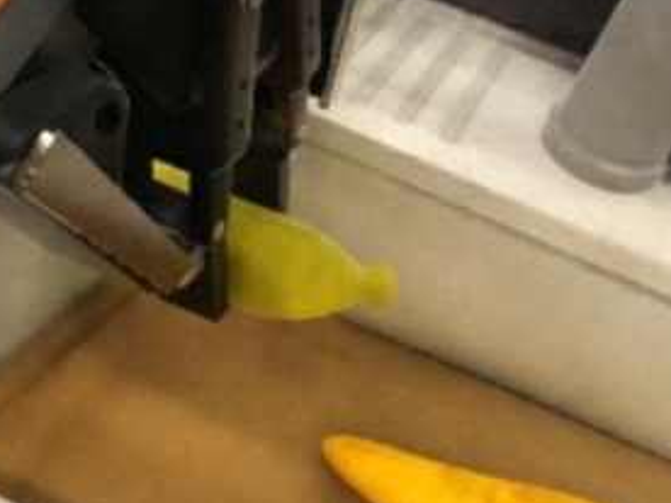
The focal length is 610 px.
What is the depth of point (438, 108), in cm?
23.8
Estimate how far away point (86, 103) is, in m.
0.09
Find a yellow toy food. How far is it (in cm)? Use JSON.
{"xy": [273, 280], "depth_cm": 17.8}
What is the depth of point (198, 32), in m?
0.11
